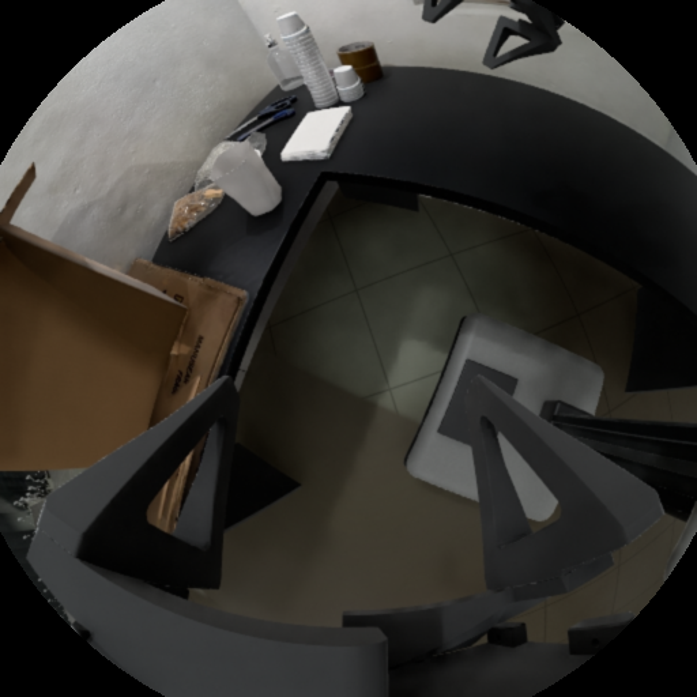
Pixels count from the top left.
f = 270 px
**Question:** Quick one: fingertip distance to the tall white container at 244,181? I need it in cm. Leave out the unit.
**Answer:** 35.3

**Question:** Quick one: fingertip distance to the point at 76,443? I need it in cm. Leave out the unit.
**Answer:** 43.8

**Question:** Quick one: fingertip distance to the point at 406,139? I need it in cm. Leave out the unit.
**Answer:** 43.2

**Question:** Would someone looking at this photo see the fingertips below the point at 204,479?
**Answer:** no

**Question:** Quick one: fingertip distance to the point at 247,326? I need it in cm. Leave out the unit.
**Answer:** 30.0

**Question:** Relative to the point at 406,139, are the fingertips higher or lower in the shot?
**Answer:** lower

